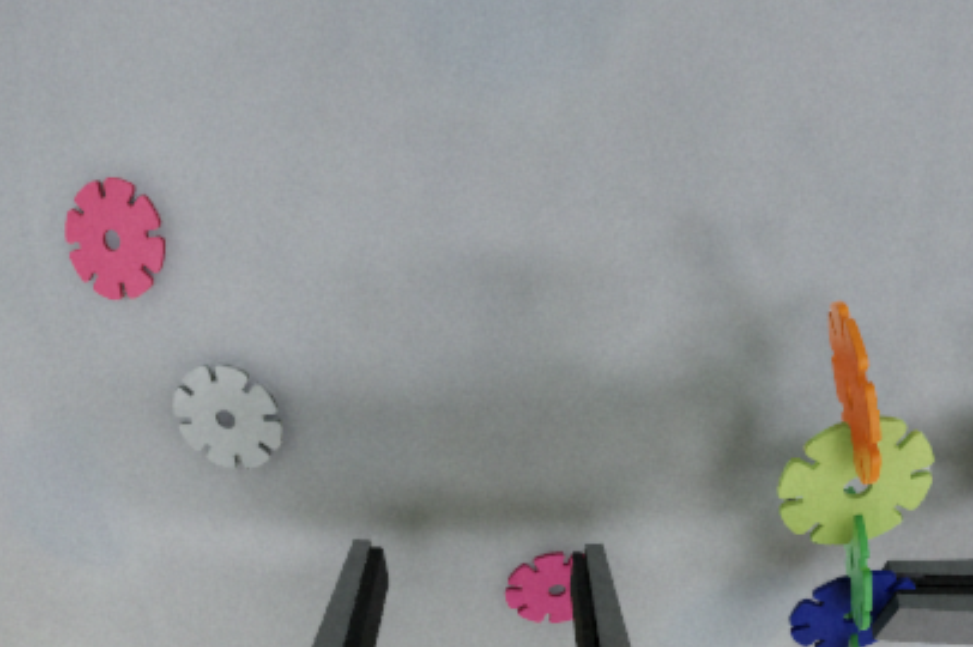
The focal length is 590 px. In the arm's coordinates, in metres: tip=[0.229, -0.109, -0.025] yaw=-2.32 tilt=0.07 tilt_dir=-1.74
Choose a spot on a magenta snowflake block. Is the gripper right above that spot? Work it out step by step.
Magenta snowflake block: at (559, 573)
Where the gripper would land: (475, 479)
Gap right in the image ≈ 0.025 m
Gap up in the image ≈ -0.037 m
Image right, in the arm's axes = (cos(yaw), sin(yaw)) = (cos(-2.32), sin(-2.32)) = (-0.681, -0.732)
Image up, in the arm's axes = (-sin(yaw), cos(yaw)) = (0.732, -0.681)
Move = gap right · image right + gap up · image up = 0.025 · (-0.681, -0.732) + (-0.037) · (0.732, -0.681) = (-0.044, 0.007) m
Target = tip + move = (0.229, -0.109) + (-0.044, 0.007) = (0.185, -0.102) m
Distance to move = √((-0.044)² + 0.007²) = 0.045 m
Lined up (within 0.02 m)? 0.045 ≥ 0.02, so no
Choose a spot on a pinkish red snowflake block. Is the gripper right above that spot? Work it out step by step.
Pinkish red snowflake block: at (85, 259)
Where the gripper would land: (475, 479)
Gap right in the image ≈ -0.104 m
Gap up in the image ≈ 0.066 m
Image right, in the arm's axes = (cos(yaw), sin(yaw)) = (cos(-2.32), sin(-2.32)) = (-0.681, -0.732)
Image up, in the arm's axes = (-sin(yaw), cos(yaw)) = (0.732, -0.681)
Move = gap right · image right + gap up · image up = -0.104 · (-0.681, -0.732) + 0.066 · (0.732, -0.681) = (0.119, 0.031) m
Target = tip + move = (0.229, -0.109) + (0.119, 0.031) = (0.348, -0.078) m
Distance to move = √(0.119² + 0.031²) = 0.123 m
Lined up (within 0.02 m)? 0.123 ≥ 0.02, so no
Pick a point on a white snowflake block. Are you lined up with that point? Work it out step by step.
White snowflake block: at (219, 396)
Where the gripper would land: (475, 479)
Gap right in the image ≈ -0.068 m
Gap up in the image ≈ 0.027 m
Image right, in the arm's axes = (cos(yaw), sin(yaw)) = (cos(-2.32), sin(-2.32)) = (-0.681, -0.732)
Image up, in the arm's axes = (-sin(yaw), cos(yaw)) = (0.732, -0.681)
Move = gap right · image right + gap up · image up = -0.068 · (-0.681, -0.732) + 0.027 · (0.732, -0.681) = (0.066, 0.031) m
Target = tip + move = (0.229, -0.109) + (0.066, 0.031) = (0.295, -0.078) m
Distance to move = √(0.066² + 0.031²) = 0.073 m
Lined up (within 0.02 m)? 0.073 ≥ 0.02, so no
